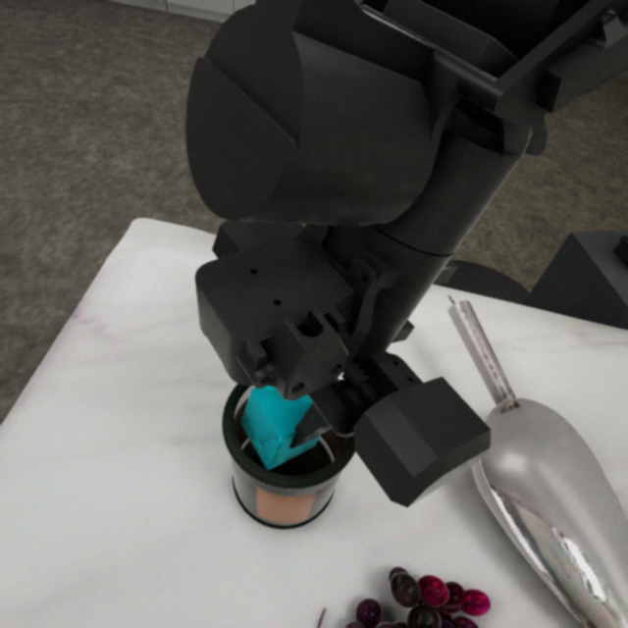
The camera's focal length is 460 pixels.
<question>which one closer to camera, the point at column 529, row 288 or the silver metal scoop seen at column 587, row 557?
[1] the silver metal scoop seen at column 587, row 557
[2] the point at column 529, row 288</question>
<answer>[1] the silver metal scoop seen at column 587, row 557</answer>
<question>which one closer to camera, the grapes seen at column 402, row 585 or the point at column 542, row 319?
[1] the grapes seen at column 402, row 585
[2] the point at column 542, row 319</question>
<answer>[1] the grapes seen at column 402, row 585</answer>
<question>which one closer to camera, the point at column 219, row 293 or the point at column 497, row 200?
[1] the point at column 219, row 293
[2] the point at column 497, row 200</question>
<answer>[1] the point at column 219, row 293</answer>
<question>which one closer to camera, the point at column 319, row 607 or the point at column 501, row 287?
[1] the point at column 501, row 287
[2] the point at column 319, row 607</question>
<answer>[2] the point at column 319, row 607</answer>
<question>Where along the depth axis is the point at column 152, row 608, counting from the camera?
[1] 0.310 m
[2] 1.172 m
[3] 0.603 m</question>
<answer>[1] 0.310 m</answer>
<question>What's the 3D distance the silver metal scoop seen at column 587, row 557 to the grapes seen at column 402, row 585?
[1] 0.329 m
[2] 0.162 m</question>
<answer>[2] 0.162 m</answer>
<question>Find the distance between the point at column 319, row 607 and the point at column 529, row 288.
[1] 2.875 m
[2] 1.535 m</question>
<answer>[2] 1.535 m</answer>
